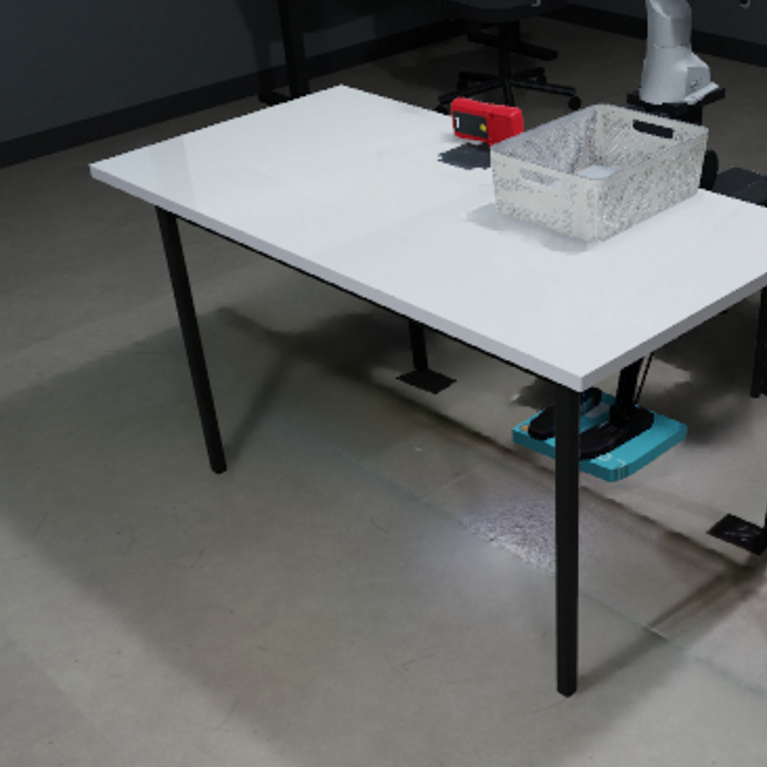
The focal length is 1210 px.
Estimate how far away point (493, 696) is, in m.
2.437
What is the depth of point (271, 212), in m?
2.533
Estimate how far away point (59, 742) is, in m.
2.385
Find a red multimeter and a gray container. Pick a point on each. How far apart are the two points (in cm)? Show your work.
Red multimeter: at (510, 124), depth ≈ 272.4 cm
Gray container: at (575, 193), depth ≈ 229.9 cm
Gap in the image plane ≈ 30.2 cm
Depth gap = 272.4 - 229.9 = 42.5 cm
Total distance = √(gap in the image plane² + depth gap²) = √(30.2² + 42.5²) = 52.1 cm
